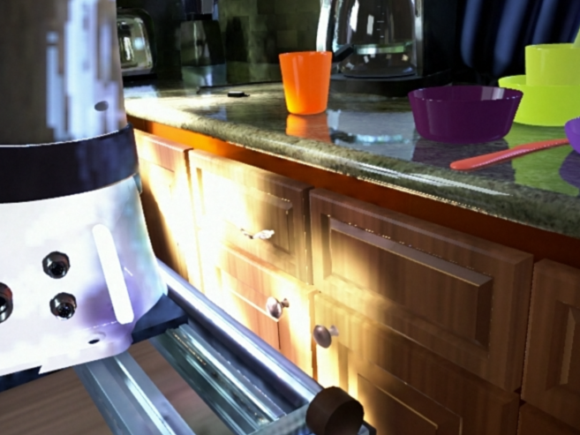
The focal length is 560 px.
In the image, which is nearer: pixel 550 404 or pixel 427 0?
pixel 550 404

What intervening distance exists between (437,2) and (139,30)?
0.76 meters

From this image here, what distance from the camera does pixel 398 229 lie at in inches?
23.13

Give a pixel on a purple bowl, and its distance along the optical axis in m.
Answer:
(461,111), 0.572 m

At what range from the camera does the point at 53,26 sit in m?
0.33

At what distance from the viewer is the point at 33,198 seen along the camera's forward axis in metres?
0.35

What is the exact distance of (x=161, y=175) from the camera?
1070 millimetres

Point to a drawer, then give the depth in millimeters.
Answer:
(455, 306), 555 millimeters

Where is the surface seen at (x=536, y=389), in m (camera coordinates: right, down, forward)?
(0.218, 0.152, 0.504)

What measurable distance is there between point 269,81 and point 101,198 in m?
0.90

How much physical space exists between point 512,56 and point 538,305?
653mm

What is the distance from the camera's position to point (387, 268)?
618 mm

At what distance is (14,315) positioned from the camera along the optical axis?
364mm

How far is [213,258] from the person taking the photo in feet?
3.17

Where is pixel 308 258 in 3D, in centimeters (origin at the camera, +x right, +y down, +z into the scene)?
(2.4, 5.5, 74.0)

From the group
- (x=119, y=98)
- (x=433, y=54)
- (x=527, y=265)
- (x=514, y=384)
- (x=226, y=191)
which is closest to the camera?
(x=119, y=98)

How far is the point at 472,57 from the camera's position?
1.08 meters

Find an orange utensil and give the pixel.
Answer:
(505, 153)

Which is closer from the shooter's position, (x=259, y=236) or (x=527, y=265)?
(x=527, y=265)

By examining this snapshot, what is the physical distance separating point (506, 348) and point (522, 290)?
0.195 feet
